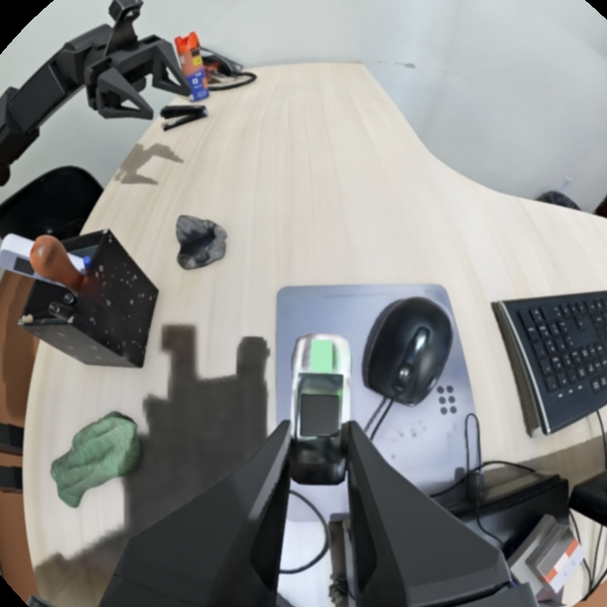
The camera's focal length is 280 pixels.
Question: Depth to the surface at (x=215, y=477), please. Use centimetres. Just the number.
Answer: 20

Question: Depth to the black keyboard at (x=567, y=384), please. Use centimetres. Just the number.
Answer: 19

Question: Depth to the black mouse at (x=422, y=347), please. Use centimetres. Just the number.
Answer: 21

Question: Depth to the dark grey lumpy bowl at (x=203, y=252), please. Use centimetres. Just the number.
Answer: 31

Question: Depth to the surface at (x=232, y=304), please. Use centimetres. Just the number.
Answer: 28

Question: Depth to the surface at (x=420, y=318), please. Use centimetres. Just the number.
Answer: 22

